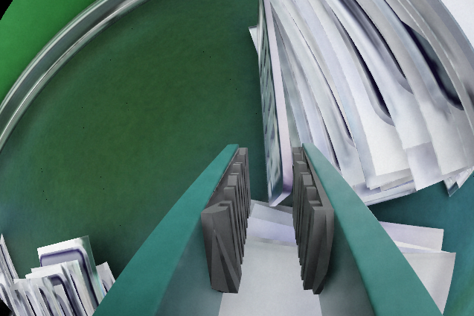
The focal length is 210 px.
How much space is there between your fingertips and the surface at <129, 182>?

About 136 mm

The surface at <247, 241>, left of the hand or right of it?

Left

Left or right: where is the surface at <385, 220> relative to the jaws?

Right

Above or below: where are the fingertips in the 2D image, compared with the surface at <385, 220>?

Above

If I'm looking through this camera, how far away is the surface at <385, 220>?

About 147 mm

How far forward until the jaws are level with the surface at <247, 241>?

About 19 mm

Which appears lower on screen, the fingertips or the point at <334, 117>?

The fingertips

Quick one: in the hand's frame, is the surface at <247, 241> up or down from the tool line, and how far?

Down 49 mm

